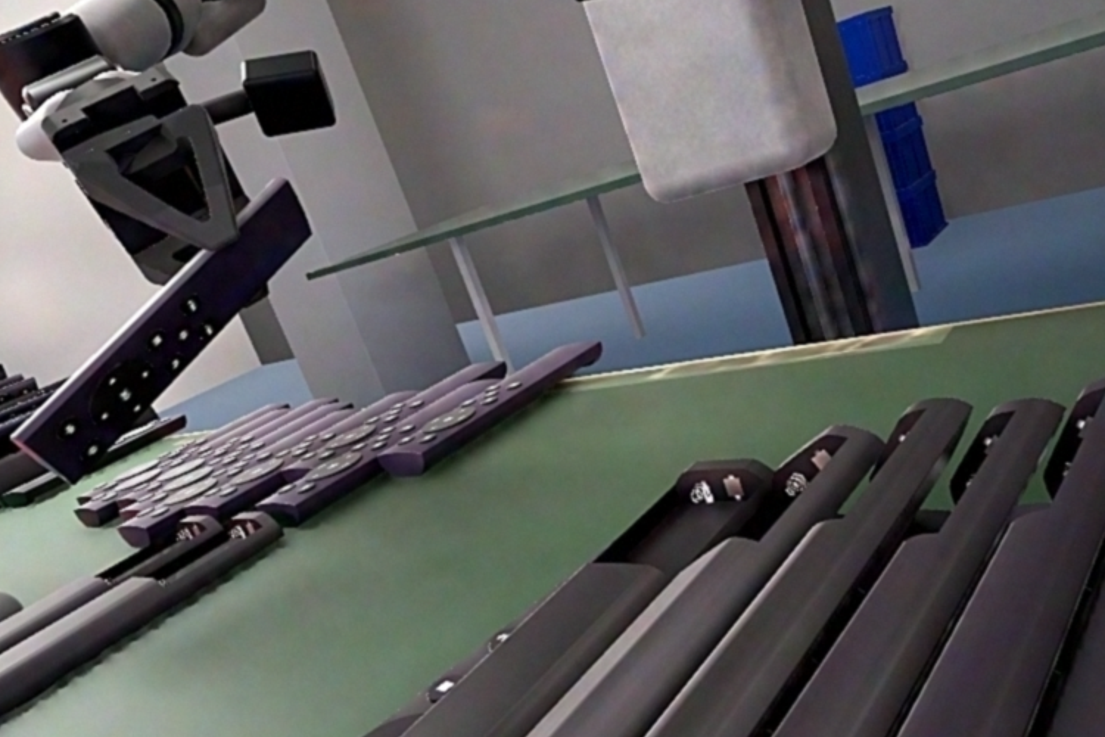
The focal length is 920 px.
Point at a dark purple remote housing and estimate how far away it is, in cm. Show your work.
Location: (100, 411)
Opposite edges: (39, 464), (300, 203)
Span in pixels = sqrt((300 - 39)**2 + (464 - 203)**2) = 369 px
Physical span ~ 16.8 cm
Distance from the camera = focal length * physical span / span in pixels = 920 * 16.8 / 369 = 41.9 cm
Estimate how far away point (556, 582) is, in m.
0.337
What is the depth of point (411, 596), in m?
0.368
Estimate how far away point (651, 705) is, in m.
0.177
